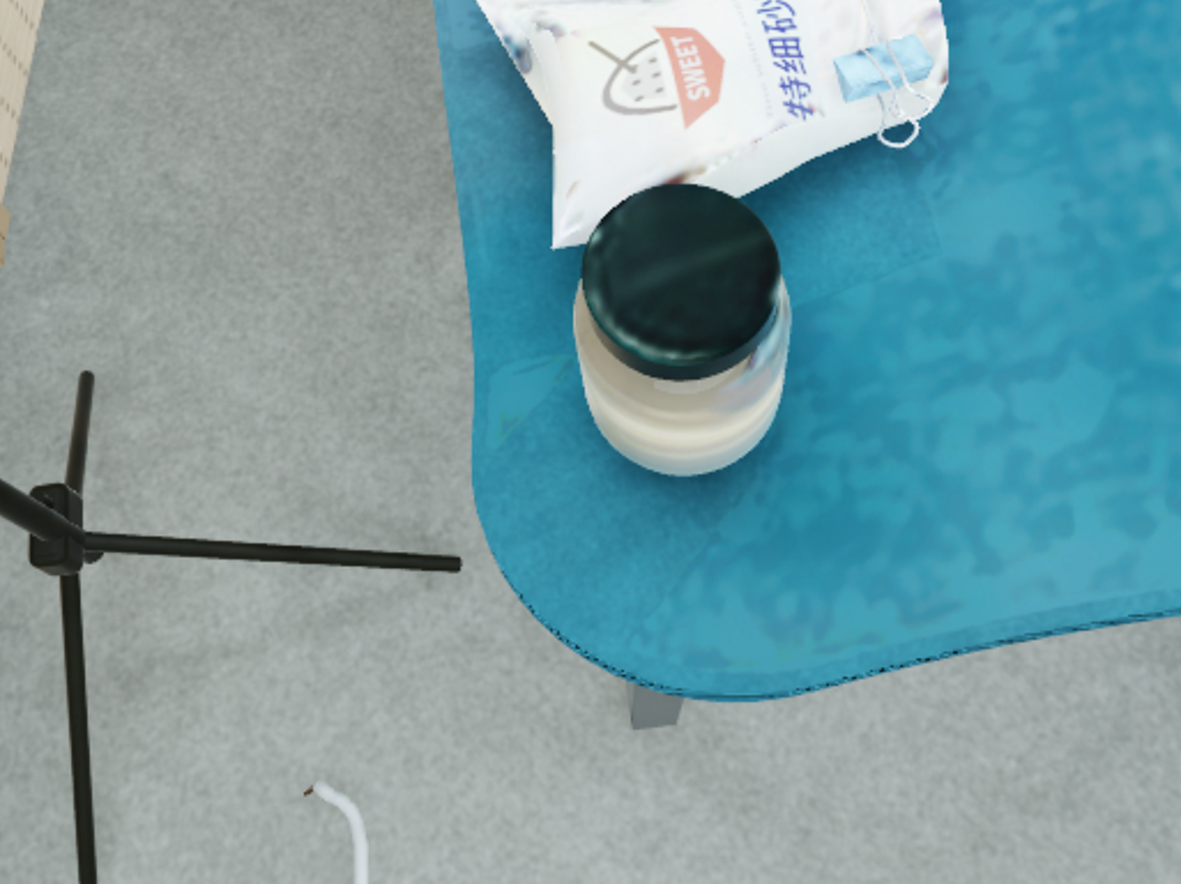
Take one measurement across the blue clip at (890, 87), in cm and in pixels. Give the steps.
Physical size ≈ 3.8 cm
Opposite edges: (877, 46), (909, 142)
Apparent size = √((909 - 877)² + (142 - 46)²) = 101 px
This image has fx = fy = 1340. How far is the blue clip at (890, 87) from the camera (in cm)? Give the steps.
Depth = focal length × physical size / apparent size = 1340 × 3.8 / 101 = 50.4 cm
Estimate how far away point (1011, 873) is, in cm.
112.1
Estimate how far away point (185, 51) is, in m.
1.482
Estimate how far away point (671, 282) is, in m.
0.417
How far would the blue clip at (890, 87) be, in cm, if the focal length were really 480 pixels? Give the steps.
Depth = focal length × physical size / apparent size = 480 × 3.8 / 101 = 18.1 cm
